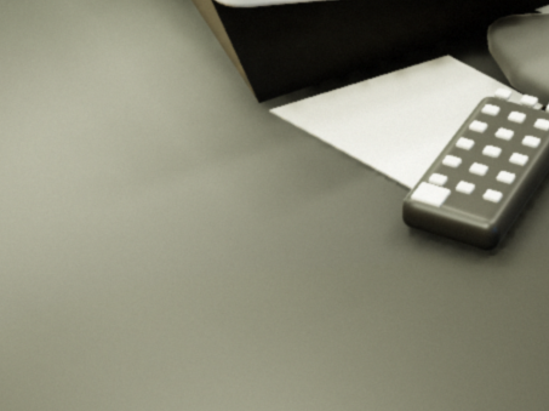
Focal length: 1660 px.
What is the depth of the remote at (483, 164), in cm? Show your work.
Physical span ≈ 4.2 cm
Edges: (449, 141), (530, 196)
Apparent span = sqrt((530 - 449)^2 + (196 - 141)^2) = 98 px
Distance = focal length * physical span / apparent span = 1660 * 4.2 / 98 = 71.1 cm
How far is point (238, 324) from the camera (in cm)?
63.5
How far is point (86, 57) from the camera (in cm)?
80.4
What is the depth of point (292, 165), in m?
0.719
